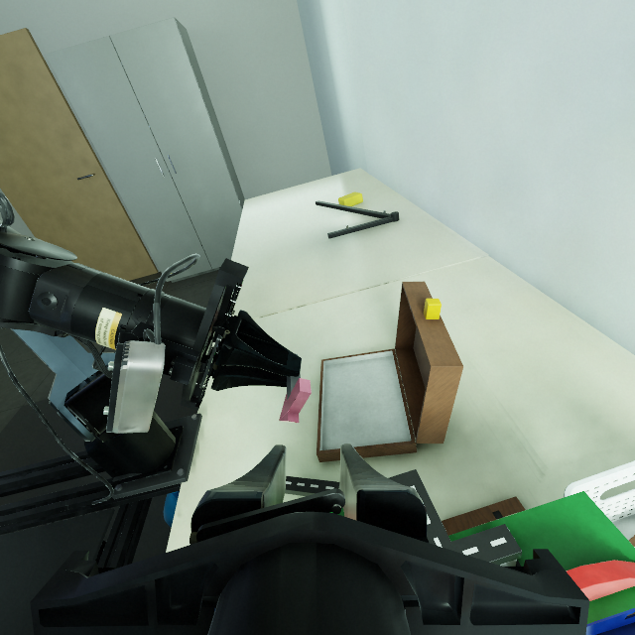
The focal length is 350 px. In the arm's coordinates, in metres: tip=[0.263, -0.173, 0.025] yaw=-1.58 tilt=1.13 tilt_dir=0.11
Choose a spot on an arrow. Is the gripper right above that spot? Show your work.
Arrow: pixel (299, 396)
Where the gripper would land: (347, 551)
Offset right in the picture ≈ -0.020 m
Offset up in the picture ≈ 0.082 m
Picture right, in the arm's axes = (cos(yaw), sin(yaw)) = (cos(-1.58), sin(-1.58)) = (-0.009, -1.000)
Picture up, in the arm's axes = (-sin(yaw), cos(yaw)) = (1.000, -0.009)
Move = offset right × picture right + offset up × picture up = -0.020 × (-0.009, -1.000) + 0.082 × (1.000, -0.009) = (0.082, 0.019) m
Target = tip + move = (0.263, -0.173) + (0.082, 0.019) = (0.345, -0.154) m
Distance to move = √(0.082² + 0.019²) = 0.084 m
Lined up (within 0.02 m)? 0.084 ≥ 0.02, so no
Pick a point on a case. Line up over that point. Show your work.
Case: pixel (383, 421)
Where the gripper would land: (347, 551)
Offset right in the picture ≈ 0.042 m
Offset up in the picture ≈ 0.230 m
Picture right, in the arm's axes = (cos(yaw), sin(yaw)) = (cos(-1.58), sin(-1.58)) = (-0.009, -1.000)
Picture up, in the arm's axes = (-sin(yaw), cos(yaw)) = (1.000, -0.009)
Move = offset right × picture right + offset up × picture up = 0.042 × (-0.009, -1.000) + 0.230 × (1.000, -0.009) = (0.230, -0.044) m
Target = tip + move = (0.263, -0.173) + (0.230, -0.044) = (0.493, -0.217) m
Distance to move = √(0.230² + (-0.044)²) = 0.234 m
Lined up before moving (within 0.02 m)? 0.234 ≥ 0.02, so no
